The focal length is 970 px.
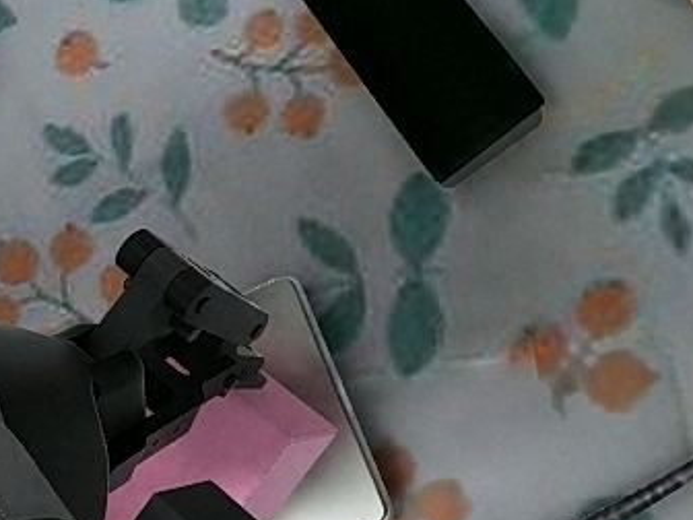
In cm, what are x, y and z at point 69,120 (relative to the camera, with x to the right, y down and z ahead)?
(-12.3, -6.2, 43.0)

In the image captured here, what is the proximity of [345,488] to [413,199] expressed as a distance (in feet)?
0.379

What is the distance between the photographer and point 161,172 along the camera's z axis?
415 millimetres

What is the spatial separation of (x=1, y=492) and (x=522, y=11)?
29.7cm

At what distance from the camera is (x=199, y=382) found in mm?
275

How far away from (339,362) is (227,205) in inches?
3.22

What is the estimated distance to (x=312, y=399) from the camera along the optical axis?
0.367m

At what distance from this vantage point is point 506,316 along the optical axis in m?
0.369

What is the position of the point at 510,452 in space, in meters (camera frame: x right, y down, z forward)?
(0.062, 0.073, 0.362)

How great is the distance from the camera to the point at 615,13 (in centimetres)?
37.4

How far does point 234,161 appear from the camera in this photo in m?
0.407

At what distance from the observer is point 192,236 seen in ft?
1.336

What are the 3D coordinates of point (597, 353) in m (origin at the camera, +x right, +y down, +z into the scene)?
(0.093, 0.035, 0.359)

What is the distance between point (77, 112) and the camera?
0.429 m

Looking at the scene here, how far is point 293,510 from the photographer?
363 mm
